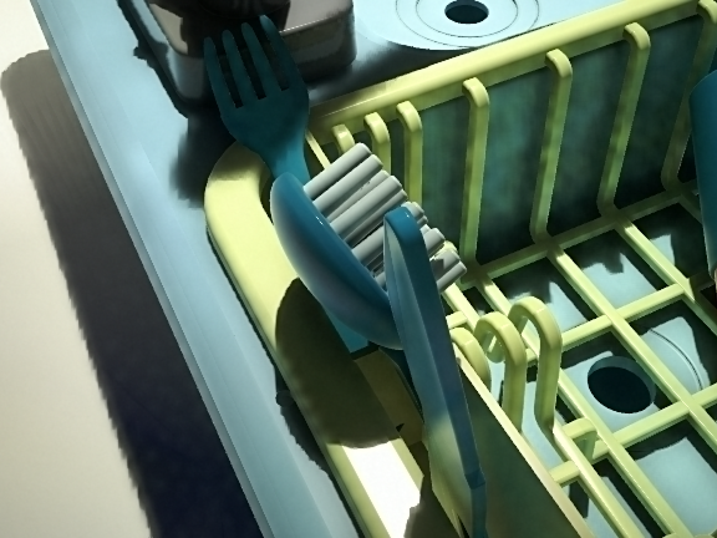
(1) hey which is further back, the yellow green dish rack at column 512, row 513 or the blue toy fork at column 265, row 128
Solution: the blue toy fork
(2) Estimate the distance that separates the blue toy utensil at column 456, row 457 and the blue toy fork at column 265, row 128. In centimeters, please.
Solution: approximately 10.1 cm
(3) Let me know the depth of the blue toy utensil at column 456, row 457. In centimeters, please.
Solution: approximately 12.0 cm
